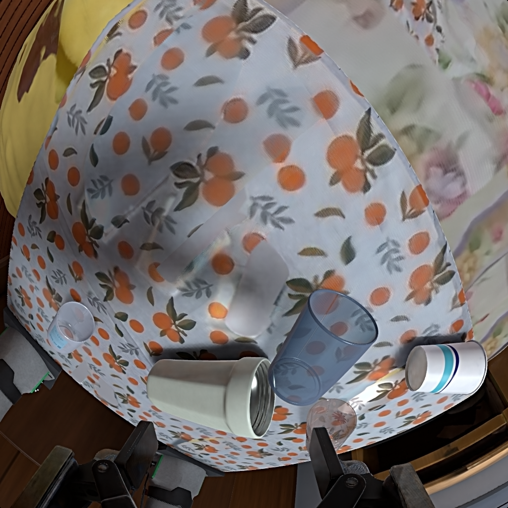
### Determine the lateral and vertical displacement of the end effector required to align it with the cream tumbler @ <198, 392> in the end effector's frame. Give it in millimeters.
42mm to the left and 37mm down

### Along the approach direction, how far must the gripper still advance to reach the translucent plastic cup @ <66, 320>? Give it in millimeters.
about 181mm

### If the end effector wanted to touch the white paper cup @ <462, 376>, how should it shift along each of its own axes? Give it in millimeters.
234mm to the right, 31mm down and 54mm forward

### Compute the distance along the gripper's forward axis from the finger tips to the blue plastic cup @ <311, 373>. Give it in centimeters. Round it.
about 6cm

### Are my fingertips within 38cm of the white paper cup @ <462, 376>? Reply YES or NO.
YES

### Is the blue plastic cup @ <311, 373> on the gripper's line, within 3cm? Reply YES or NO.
NO

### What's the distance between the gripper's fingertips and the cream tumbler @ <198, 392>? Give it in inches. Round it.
about 4in

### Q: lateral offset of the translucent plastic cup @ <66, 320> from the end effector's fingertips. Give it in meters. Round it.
0.28m to the left

